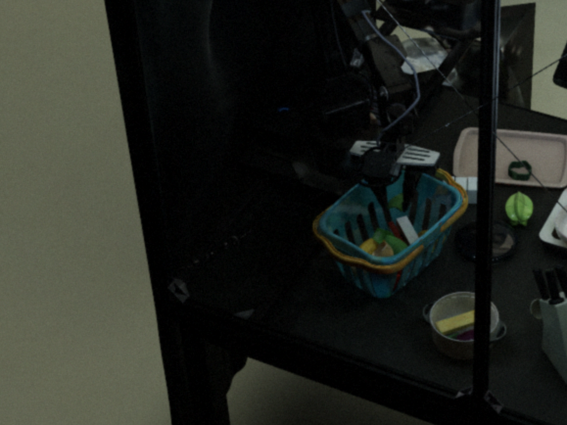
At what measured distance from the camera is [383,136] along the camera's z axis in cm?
281.9

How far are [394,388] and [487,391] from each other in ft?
0.548

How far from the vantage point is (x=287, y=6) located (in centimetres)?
315.6

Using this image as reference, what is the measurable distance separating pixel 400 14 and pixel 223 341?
89.6cm

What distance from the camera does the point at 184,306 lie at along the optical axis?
295.8 cm

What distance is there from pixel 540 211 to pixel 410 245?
351 millimetres

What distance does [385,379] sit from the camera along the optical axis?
2.803m

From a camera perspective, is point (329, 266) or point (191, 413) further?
point (191, 413)

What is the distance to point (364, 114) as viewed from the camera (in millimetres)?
3093

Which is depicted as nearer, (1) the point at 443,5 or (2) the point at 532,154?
(2) the point at 532,154

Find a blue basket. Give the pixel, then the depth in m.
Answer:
(388, 273), 2.833 m

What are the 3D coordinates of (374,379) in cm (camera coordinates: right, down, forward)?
(15.2, 27.9, 281.5)

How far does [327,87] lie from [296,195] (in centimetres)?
23.2

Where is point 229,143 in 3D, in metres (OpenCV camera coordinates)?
(-0.103, -0.132, 3.231)

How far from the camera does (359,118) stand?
309.6cm

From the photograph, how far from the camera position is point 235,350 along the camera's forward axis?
2995 mm

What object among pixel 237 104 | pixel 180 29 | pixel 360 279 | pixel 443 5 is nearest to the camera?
pixel 180 29

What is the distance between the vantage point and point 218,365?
309.4 cm
